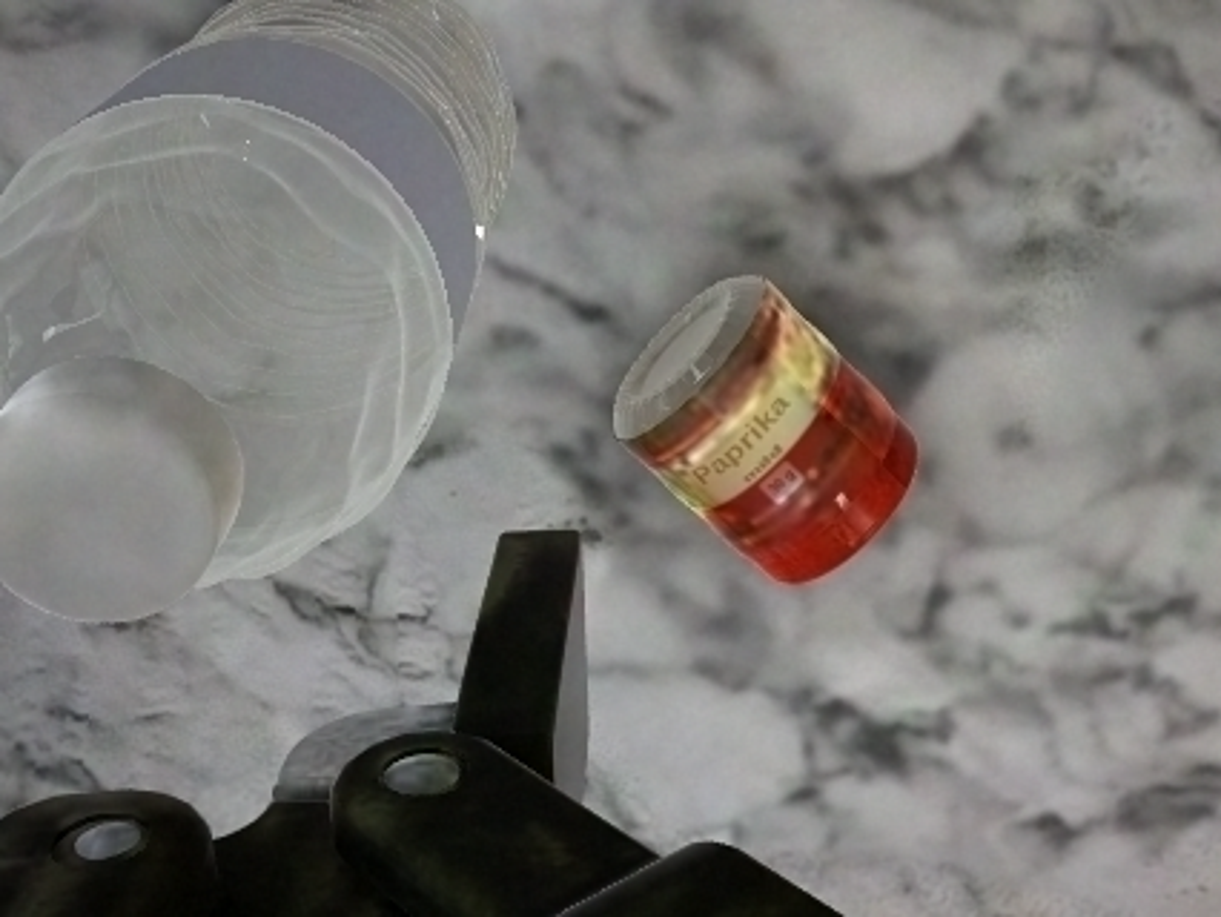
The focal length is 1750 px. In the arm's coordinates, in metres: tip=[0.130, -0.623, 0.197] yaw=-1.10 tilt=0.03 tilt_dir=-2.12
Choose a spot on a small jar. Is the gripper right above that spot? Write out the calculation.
Small jar: at (715, 434)
Spot straight below the gripper: (819, 99)
Error right in the image ~ -0.025 m
Error up in the image ~ -0.057 m
Image right, in the arm's axes = (cos(yaw), sin(yaw)) = (cos(-1.10), sin(-1.10)) = (0.454, -0.891)
Image up, in the arm's axes = (-sin(yaw), cos(yaw)) = (0.891, 0.454)
Move = error right * image right + error up * image up = -0.025 * (0.454, -0.891) + (-0.057) * (0.891, 0.454) = (-0.062, -0.004) m
Goal = tip + move = (0.130, -0.623) + (-0.062, -0.004) = (0.068, -0.627) m
Length of the move = sqrt((-0.062)**2 + (-0.004)**2) = 0.062 m
Lined up (within 0.02 m)? 0.062 >= 0.02, so no
